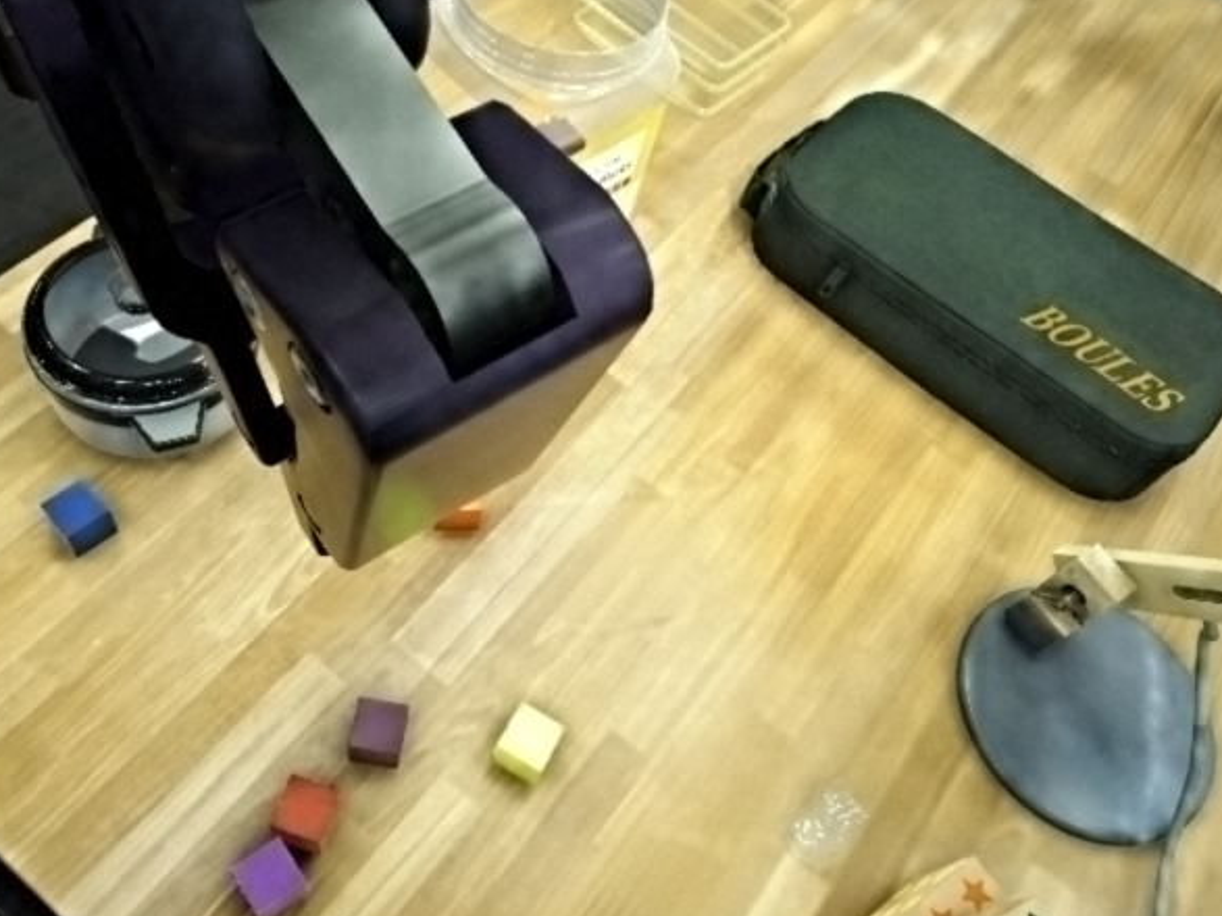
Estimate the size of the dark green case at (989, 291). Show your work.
Physical size ≈ 31.9 cm
Endpoints: (774, 152), (1211, 434)
Apparent size = √((1211 - 774)² + (434 - 152)²) = 520 px
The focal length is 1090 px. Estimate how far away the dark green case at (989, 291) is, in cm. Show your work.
Distance from the camera = focal length · physical size / apparent size = 1090 · 31.9 / 520 = 66.9 cm
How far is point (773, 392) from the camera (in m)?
0.71
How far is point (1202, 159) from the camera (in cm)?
89.8
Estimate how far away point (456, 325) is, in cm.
7.9
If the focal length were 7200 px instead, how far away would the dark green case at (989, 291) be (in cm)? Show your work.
Distance from the camera = focal length · physical size / apparent size = 7200 · 31.9 / 520 = 441.7 cm
